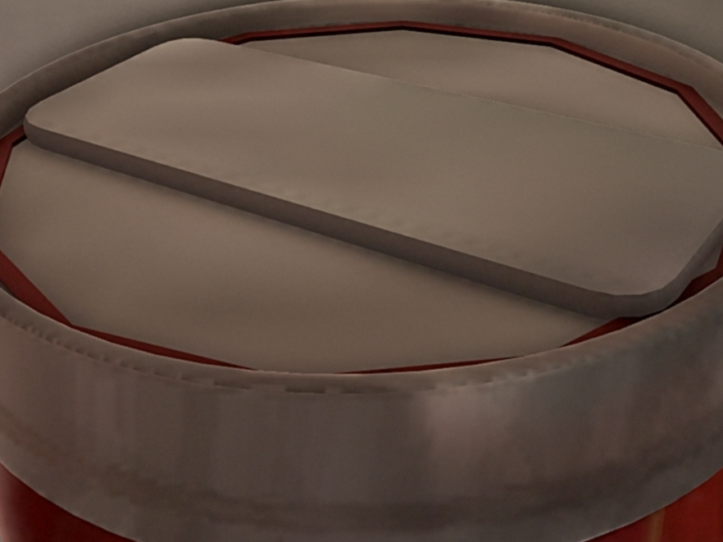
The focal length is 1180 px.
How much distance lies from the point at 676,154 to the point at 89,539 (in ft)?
0.16

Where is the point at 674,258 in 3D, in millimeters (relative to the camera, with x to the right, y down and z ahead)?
(19, -1, 73)

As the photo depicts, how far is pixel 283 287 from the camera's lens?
0.246 ft

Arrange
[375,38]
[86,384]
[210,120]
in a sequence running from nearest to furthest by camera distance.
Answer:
[86,384], [210,120], [375,38]

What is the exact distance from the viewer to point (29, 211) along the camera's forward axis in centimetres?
8.5

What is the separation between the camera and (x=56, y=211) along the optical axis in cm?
8.5

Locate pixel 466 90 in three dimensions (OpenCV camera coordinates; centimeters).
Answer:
(0.9, -1.5, 10.1)

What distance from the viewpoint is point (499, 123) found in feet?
0.29

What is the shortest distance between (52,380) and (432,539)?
2.4 cm

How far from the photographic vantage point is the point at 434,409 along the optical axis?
63 millimetres

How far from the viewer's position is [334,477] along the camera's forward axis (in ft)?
0.21

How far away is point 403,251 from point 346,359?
0.037 ft

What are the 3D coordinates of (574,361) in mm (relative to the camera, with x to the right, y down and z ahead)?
(11, 5, 64)

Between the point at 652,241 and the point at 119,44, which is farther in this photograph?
the point at 119,44

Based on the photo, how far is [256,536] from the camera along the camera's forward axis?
0.219 feet

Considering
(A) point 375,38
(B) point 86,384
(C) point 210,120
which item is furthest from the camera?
(A) point 375,38

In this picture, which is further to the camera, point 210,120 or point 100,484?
point 210,120

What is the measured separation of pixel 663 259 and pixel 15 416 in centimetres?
4.1

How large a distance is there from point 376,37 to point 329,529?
0.06 meters

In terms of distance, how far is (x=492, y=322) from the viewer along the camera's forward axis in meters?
0.07

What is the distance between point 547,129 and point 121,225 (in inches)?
1.28

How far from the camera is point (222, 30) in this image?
113 mm

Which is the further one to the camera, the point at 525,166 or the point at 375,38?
the point at 375,38
